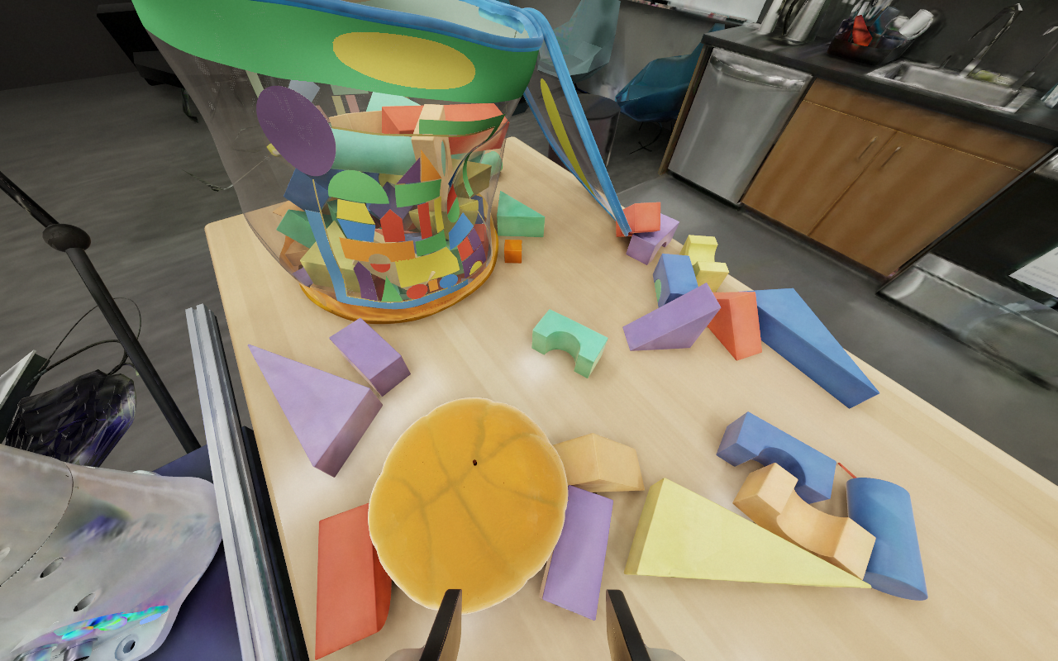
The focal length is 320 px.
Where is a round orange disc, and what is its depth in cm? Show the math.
Location: (485, 496)
Endpoints: (399, 437), (536, 573)
Size in pixels = √((536 - 399)² + (573 - 437)²) = 193 px
True size ≈ 12.4 cm
Distance = focal length · true size / size in pixels = 320 · 12.4 / 193 = 20.6 cm
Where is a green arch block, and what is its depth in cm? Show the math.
Location: (582, 345)
Endpoints: (536, 325), (599, 359)
Size in pixels = √((599 - 536)² + (359 - 325)²) = 72 px
True size ≈ 7.9 cm
Distance = focal length · true size / size in pixels = 320 · 7.9 / 72 = 35.1 cm
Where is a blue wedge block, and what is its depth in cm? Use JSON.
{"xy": [793, 344], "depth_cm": 37.1}
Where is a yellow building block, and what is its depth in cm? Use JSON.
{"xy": [736, 551], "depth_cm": 23.8}
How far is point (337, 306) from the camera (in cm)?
39.1
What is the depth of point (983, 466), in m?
0.316
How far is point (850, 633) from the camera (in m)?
0.240
